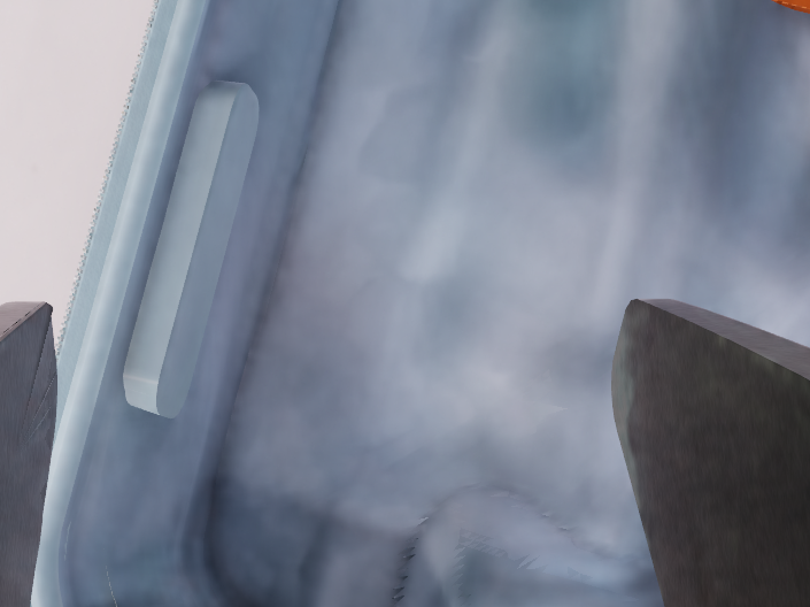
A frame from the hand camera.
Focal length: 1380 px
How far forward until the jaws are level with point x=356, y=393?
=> Estimated 19.1 cm.
